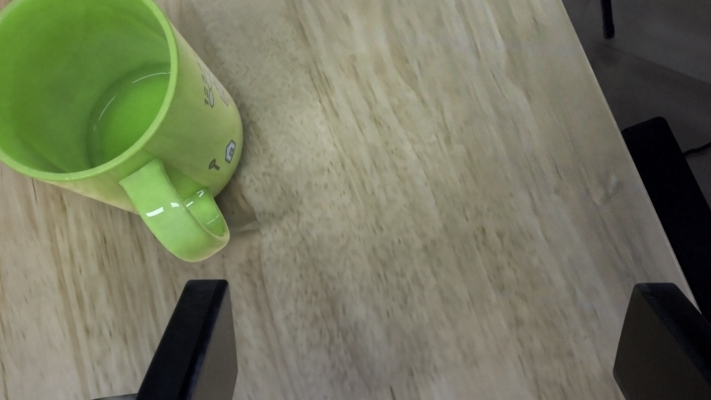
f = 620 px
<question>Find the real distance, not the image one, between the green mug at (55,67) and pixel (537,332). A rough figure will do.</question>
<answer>26 cm.</answer>
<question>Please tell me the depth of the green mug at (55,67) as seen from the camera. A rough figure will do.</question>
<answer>29 cm.</answer>
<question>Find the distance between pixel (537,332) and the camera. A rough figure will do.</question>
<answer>30 cm.</answer>
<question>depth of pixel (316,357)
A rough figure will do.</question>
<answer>30 cm.</answer>
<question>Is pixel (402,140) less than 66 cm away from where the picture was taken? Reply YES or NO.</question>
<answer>YES.</answer>
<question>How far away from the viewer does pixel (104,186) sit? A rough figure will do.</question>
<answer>25 cm.</answer>
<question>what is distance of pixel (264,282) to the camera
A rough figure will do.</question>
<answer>31 cm.</answer>
